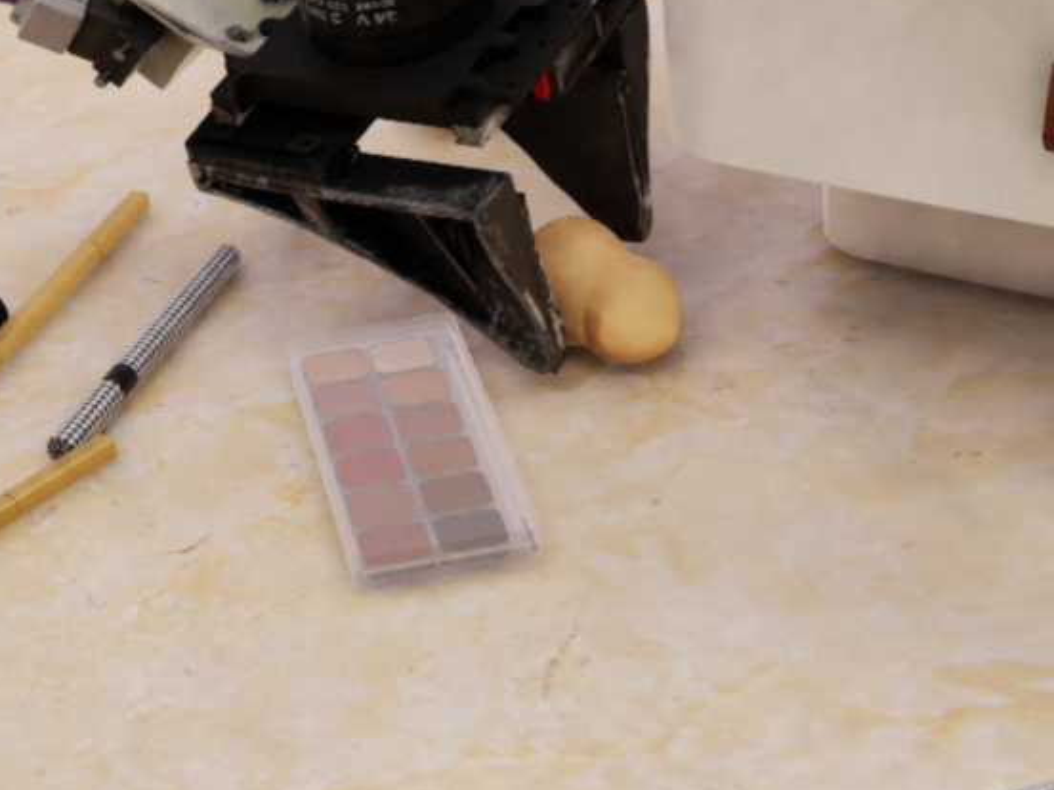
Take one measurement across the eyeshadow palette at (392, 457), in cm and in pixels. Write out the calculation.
Real size ≈ 5.5 cm
Edge pixels: (322, 479), (499, 425)
Size in the image = √((499 − 322)² + (479 − 425)²) = 185 px
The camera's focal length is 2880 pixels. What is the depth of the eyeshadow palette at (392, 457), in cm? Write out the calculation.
Depth = focal length × real size / size in the image = 2880 × 5.5 / 185 = 85.6 cm
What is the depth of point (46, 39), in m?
0.89
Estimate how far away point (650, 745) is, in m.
0.72
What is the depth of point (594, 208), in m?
0.91
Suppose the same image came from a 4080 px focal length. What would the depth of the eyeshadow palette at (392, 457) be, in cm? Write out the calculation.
Depth = focal length × real size / size in the image = 4080 × 5.5 / 185 = 121.3 cm
